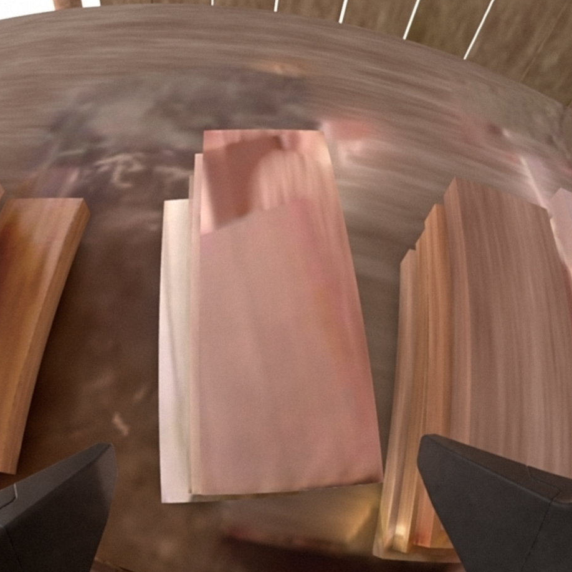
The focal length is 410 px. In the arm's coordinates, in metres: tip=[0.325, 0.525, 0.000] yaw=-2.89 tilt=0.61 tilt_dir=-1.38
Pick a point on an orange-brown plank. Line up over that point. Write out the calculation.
Orange-brown plank: at (2, 285)
Going straight down, the gripper lands at: (256, 470)
Error right in the picture ≈ -0.166 m
Error up in the picture ≈ 0.121 m
Picture right, in the arm's axes = (cos(yaw), sin(yaw)) = (cos(-2.89), sin(-2.89)) = (-0.969, -0.249)
Picture up, in the arm's axes = (-sin(yaw), cos(yaw)) = (0.249, -0.969)
Move = error right × picture right + error up × picture up = -0.166 × (-0.969, -0.249) + 0.121 × (0.249, -0.969) = (0.191, -0.076) m
Goal = tip + move = (0.325, 0.525) + (0.191, -0.076) = (0.516, 0.449) m
Distance to move = √(0.191² + (-0.076)²) = 0.206 m
Lined up to begin with (within 0.02 m)? 0.206 ≥ 0.02, so no
